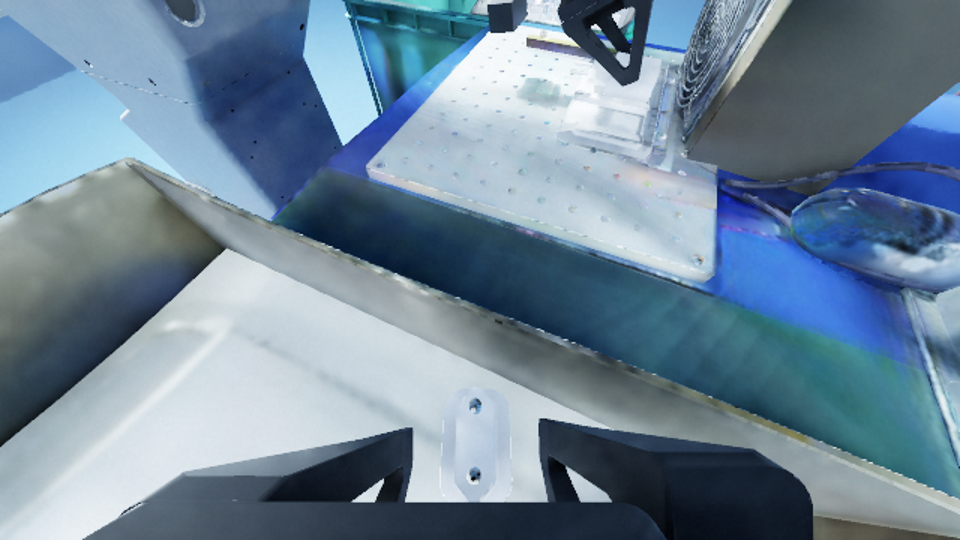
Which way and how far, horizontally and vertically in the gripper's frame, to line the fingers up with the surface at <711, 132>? Right: 186 mm, up: 176 mm.
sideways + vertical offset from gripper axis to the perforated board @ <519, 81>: Right: 45 mm, up: 276 mm.
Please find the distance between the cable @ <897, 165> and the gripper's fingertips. 326 mm.
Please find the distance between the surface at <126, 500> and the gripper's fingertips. 170 mm.
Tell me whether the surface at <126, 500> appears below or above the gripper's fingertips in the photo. Below.
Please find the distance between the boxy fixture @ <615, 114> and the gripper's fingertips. 303 mm.
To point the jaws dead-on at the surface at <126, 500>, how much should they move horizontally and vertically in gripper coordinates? Left: 162 mm, down: 42 mm.
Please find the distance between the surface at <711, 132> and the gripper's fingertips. 284 mm.
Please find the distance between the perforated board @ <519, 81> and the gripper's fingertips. 352 mm.
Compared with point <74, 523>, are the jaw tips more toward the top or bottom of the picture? Top.
